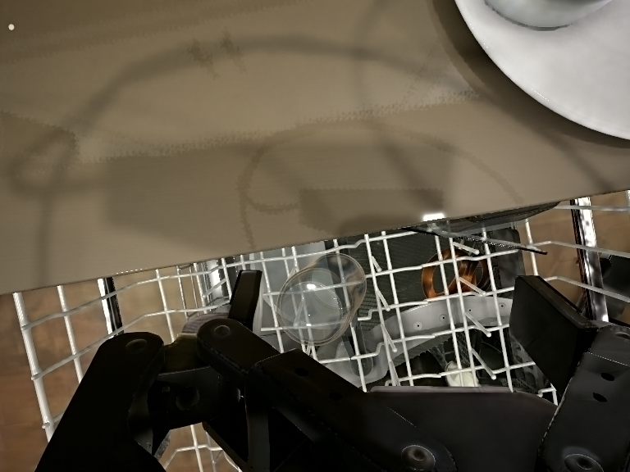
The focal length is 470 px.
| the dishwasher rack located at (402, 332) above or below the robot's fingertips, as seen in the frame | Below |
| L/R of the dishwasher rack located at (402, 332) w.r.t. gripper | Right |
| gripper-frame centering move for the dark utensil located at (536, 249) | Right by 225 mm, then down by 109 mm |
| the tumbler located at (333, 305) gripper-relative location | Left by 3 mm, then down by 108 mm, then forward by 185 mm |
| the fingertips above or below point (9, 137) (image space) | Below |
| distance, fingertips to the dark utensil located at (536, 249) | 394 mm |
